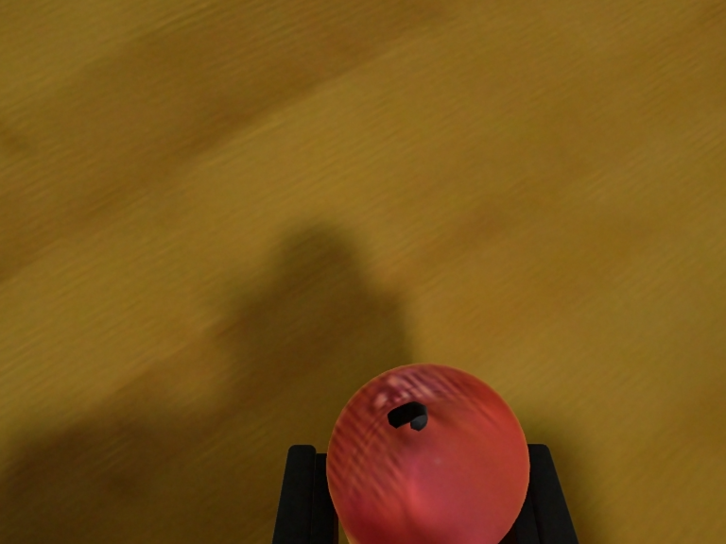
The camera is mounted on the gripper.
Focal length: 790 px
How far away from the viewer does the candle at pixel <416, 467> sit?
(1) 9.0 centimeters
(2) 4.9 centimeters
(1)
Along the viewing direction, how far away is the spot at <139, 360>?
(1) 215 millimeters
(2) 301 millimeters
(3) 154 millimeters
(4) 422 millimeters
(1)
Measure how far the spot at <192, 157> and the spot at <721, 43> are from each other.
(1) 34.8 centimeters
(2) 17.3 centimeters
(2)
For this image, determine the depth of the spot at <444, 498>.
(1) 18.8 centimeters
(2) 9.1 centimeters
(2)
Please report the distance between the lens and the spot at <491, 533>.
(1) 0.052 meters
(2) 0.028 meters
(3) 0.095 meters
(3)
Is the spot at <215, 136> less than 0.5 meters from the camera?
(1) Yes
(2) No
(1)
